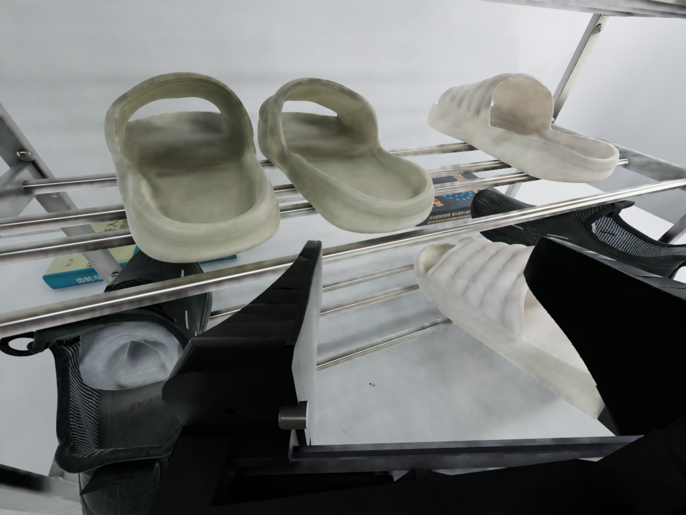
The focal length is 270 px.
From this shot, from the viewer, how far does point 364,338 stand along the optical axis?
371 mm

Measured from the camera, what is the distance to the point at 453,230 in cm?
20.2

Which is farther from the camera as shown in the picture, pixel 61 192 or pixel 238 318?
pixel 61 192

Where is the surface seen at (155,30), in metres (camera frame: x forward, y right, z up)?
(0.385, -0.271, 0.328)

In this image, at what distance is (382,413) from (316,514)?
30.3 centimetres

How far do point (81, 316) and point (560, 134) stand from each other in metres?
0.46

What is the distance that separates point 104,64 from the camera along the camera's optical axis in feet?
1.28

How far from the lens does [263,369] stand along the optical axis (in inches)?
1.71

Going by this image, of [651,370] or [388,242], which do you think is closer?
[651,370]

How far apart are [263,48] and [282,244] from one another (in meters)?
0.33

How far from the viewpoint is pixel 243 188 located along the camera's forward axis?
0.19m

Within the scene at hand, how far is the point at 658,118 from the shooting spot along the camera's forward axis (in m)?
0.91

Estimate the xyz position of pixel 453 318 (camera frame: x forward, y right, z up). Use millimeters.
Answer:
(270, 112, -62)

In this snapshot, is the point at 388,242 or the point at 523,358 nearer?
the point at 388,242

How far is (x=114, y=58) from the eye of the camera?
389 millimetres

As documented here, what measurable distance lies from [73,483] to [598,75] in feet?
3.92

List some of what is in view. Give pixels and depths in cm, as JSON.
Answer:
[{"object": "silver metal shoe rack", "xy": [677, 178], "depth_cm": 29.9}, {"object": "cream clog", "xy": [505, 131], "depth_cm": 29.8}, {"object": "green clog", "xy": [349, 201], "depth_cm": 17.0}]

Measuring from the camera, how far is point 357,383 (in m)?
0.33
